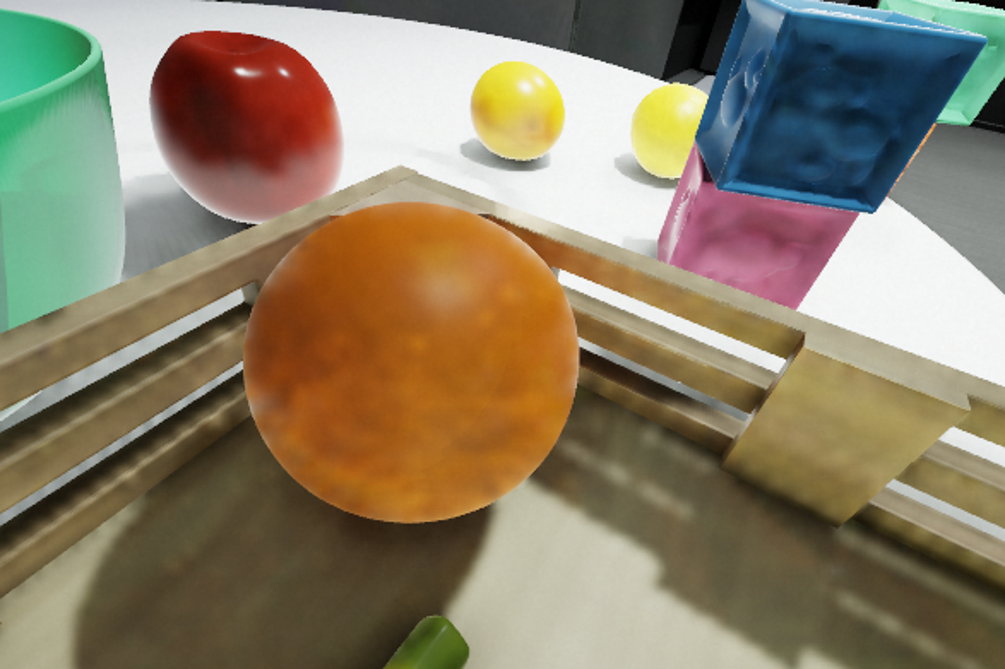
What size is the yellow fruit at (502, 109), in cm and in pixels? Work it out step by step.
Physical span ≈ 5.8 cm
Edges: (469, 109), (564, 109)
Span in the image = 564 − 469 = 95 px
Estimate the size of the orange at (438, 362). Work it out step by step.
Physical span ≈ 6.3 cm
Edges: (243, 362), (578, 362)
Span in the image = 578 − 243 = 335 px
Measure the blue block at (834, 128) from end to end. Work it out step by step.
Physical span ≈ 7.5 cm
Edges: (822, 206), (854, 6)
Span in the image = √((854 − 822)² + (206 − 6)²) = 203 px
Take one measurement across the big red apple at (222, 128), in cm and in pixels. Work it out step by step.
Physical span ≈ 7.2 cm
Edges: (161, 155), (326, 85)
Span in the image = √((326 − 161)² + (155 − 85)²) = 179 px
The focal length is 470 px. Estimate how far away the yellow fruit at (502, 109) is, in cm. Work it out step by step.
Distance from the camera = focal length × physical span / span in the image = 470 × 5.8 / 95 = 28.7 cm
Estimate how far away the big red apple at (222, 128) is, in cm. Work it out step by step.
Distance from the camera = focal length × physical span / span in the image = 470 × 7.2 / 179 = 18.9 cm
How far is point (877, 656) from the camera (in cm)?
10.1
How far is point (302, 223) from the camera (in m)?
0.123
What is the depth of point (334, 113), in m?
0.211
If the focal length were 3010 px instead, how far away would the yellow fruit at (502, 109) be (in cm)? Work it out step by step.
Distance from the camera = focal length × physical span / span in the image = 3010 × 5.8 / 95 = 183.8 cm
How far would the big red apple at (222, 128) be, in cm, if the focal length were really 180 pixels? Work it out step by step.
Distance from the camera = focal length × physical span / span in the image = 180 × 7.2 / 179 = 7.2 cm
